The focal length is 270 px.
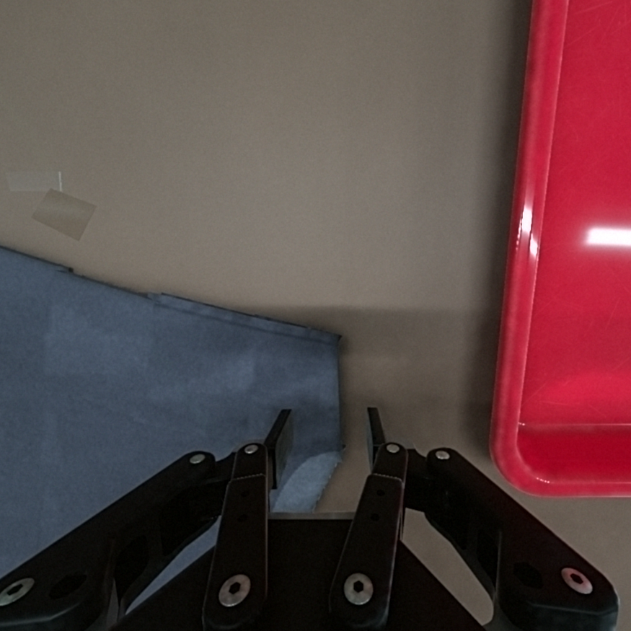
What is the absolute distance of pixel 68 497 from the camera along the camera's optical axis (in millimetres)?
226

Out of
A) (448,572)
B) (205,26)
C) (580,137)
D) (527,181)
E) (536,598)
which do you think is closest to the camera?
(536,598)

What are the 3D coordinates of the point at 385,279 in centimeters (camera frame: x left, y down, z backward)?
(-5.2, -2.2, -17.1)

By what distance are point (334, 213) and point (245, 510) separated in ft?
0.50

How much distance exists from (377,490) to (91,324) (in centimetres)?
20.2

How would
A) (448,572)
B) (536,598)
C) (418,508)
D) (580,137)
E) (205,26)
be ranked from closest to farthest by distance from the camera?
(536,598) < (418,508) < (580,137) < (205,26) < (448,572)

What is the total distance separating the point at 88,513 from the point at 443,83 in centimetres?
37.2

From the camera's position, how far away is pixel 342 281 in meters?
0.18

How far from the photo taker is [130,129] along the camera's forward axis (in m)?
0.18

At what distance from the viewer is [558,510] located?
0.17m

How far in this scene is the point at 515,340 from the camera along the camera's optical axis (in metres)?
0.13

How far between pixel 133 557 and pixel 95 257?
0.567 ft

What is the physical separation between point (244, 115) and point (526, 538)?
22.5 cm

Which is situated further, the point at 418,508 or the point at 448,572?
the point at 448,572

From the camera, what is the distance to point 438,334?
0.17 m

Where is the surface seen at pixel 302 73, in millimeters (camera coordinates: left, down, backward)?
(0, -135, -164)

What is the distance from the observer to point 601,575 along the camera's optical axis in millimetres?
49

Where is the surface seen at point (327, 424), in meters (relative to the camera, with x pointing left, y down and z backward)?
(-0.015, 0.075, -0.182)

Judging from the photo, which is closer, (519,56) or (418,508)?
(418,508)

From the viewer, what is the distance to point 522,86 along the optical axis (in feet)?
0.47

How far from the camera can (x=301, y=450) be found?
18.8 centimetres

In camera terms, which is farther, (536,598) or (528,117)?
(528,117)

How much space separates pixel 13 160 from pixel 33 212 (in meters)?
0.03
